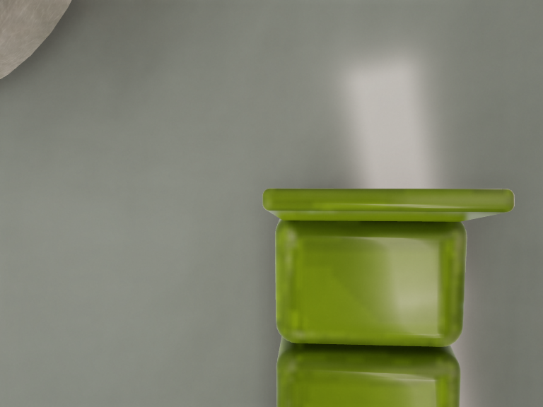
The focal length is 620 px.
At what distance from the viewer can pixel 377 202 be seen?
7.9 centimetres

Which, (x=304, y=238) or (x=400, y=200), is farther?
(x=304, y=238)

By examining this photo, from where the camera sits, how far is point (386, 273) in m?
0.109

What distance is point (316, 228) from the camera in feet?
0.358

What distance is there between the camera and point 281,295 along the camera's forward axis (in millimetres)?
112

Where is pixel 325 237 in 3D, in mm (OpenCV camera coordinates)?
(9, 6, 109)

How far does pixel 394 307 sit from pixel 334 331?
0.45 inches

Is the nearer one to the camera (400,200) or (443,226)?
(400,200)

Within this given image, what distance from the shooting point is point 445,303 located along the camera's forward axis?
0.109 metres

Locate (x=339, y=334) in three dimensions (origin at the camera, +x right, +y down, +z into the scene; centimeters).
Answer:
(1.2, 2.3, 11.2)

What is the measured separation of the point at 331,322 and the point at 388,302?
0.011 m

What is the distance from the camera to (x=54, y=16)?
113 millimetres

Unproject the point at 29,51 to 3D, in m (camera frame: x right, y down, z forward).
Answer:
(-0.045, -0.028, 0.116)

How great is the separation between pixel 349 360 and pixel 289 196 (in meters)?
0.046

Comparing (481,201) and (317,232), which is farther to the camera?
(317,232)

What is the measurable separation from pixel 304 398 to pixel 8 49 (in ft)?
0.265

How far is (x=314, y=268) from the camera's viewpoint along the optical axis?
0.360 feet

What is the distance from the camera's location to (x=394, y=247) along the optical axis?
4.25 inches

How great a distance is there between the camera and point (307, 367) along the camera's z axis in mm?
114
